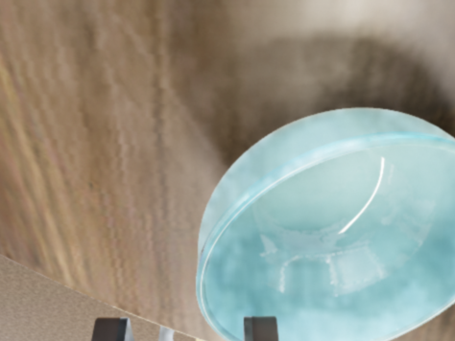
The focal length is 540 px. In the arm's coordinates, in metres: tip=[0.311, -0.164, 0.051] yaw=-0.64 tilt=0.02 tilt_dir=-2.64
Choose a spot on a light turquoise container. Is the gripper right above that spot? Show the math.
Light turquoise container: at (313, 197)
Spot straight below the gripper: (201, 173)
Offset right in the image ≈ 0.034 m
Offset up in the image ≈ -0.004 m
Image right, in the arm's axes = (cos(yaw), sin(yaw)) = (cos(-0.64), sin(-0.64)) = (0.802, -0.597)
Image up, in the arm's axes = (-sin(yaw), cos(yaw)) = (0.597, 0.802)
Move = offset right · image right + offset up · image up = 0.034 · (0.802, -0.597) + (-0.004) · (0.597, 0.802) = (0.025, -0.024) m
Target = tip + move = (0.311, -0.164) + (0.025, -0.024) = (0.336, -0.188) m
Length of the move = √(0.025² + (-0.024)²) = 0.035 m
Lined up (within 0.02 m)? 0.035 ≥ 0.02, so no
